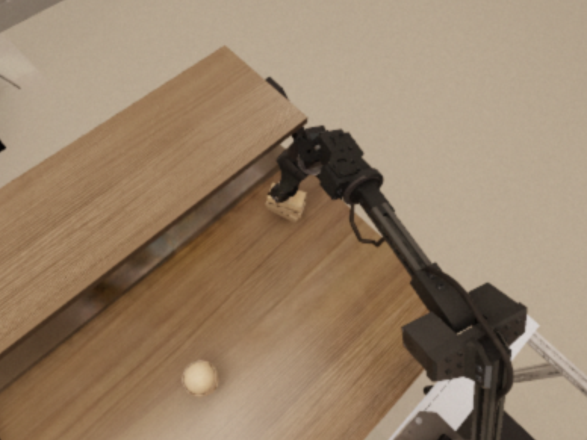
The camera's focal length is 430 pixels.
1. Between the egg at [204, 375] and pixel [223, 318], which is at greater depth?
Pixel [223, 318], by depth.
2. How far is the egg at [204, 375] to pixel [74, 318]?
Best guess: 9.7 inches.
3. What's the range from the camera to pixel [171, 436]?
Close to 23.9 inches.
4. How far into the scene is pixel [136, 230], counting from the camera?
Approximately 23.4 inches.
